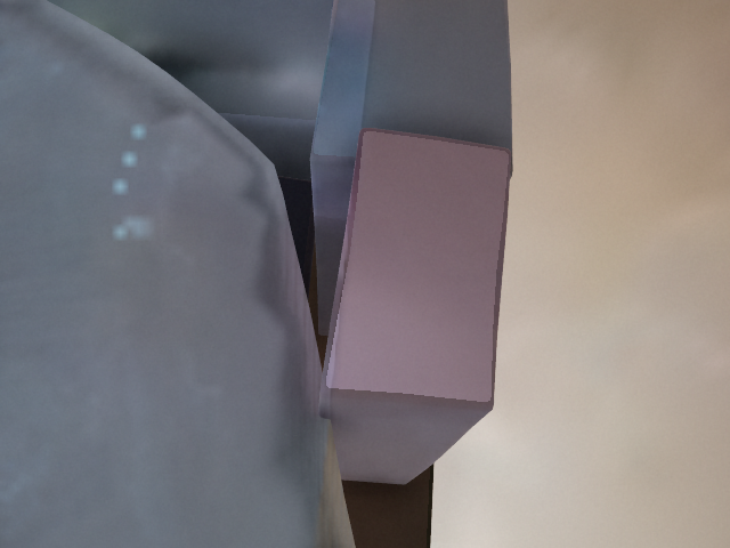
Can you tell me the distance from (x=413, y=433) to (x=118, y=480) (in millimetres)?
68

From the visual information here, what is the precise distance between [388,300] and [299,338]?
0.030 m

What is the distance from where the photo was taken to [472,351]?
4.94 inches

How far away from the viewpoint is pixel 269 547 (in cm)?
12.6

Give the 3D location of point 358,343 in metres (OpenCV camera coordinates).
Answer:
(-0.001, 0.015, 0.127)

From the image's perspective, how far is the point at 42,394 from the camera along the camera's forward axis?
132 millimetres

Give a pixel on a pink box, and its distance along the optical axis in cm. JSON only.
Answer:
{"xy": [396, 271], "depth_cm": 12.8}

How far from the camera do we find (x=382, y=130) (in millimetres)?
130

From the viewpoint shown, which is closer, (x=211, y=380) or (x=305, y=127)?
(x=211, y=380)

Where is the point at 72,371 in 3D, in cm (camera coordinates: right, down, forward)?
(-6.6, 2.2, 13.3)

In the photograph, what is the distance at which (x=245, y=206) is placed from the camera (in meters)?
0.163

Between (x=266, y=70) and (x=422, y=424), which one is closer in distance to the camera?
(x=422, y=424)

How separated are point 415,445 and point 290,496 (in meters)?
0.041

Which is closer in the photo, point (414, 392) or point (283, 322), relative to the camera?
point (414, 392)

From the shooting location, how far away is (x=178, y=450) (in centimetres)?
12.7

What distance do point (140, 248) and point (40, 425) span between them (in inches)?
1.81

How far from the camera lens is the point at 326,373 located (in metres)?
0.126

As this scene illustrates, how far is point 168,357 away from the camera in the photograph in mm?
134
